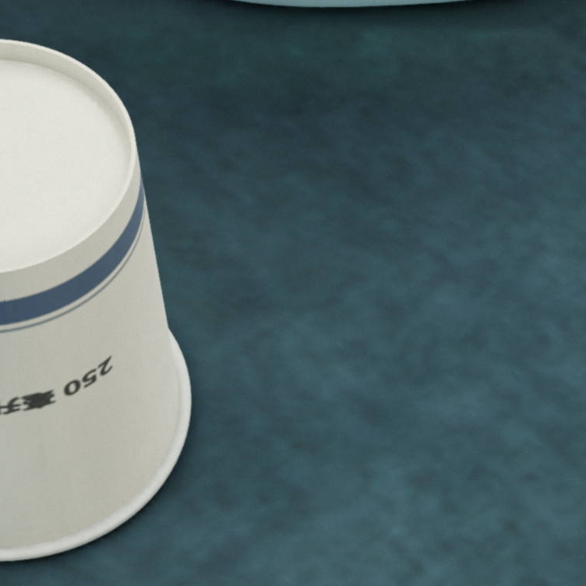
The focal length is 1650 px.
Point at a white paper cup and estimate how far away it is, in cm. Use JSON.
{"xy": [49, 279], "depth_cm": 27.8}
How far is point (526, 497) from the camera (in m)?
0.35
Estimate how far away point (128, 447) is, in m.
0.33
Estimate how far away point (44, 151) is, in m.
0.29
